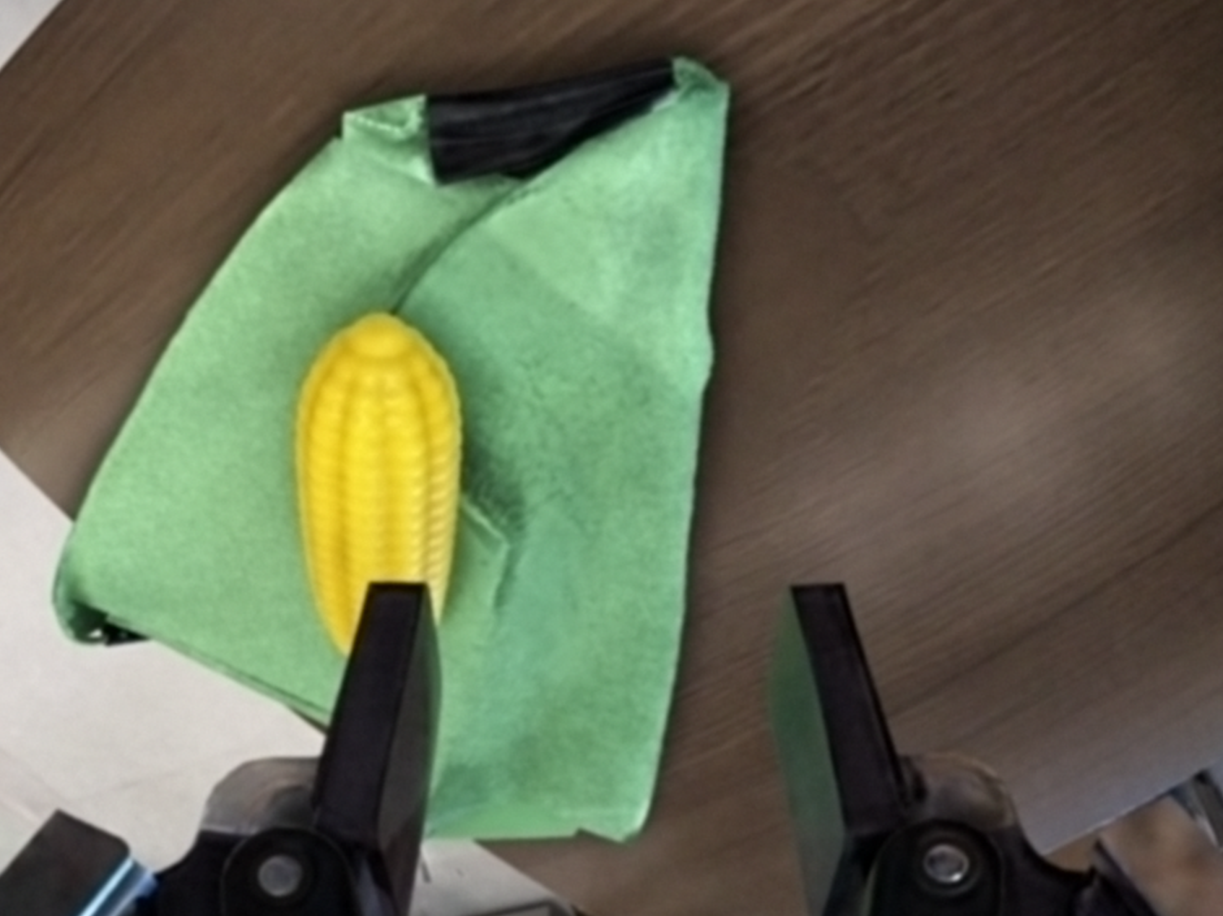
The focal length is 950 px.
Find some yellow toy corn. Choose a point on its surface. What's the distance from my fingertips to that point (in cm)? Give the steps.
Where the fingertips would meet: pixel (605, 623), depth ~ 11.7 cm
Yellow toy corn: pixel (400, 427), depth ~ 17.5 cm
Ahead = object depth - fingertip depth = 17.5 - 11.7 = 5.8 cm
Right of the fingertips ~ -3.8 cm
Down from the fingertips ~ -1.8 cm
Total distance = sqrt(ahead**2 + right**2 + down**2) = sqrt(5.8**2 + (-3.8)**2 + (-1.8)**2) = 7.2 cm
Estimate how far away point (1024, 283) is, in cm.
20.8
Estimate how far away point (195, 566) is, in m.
0.24
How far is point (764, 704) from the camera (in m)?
0.27
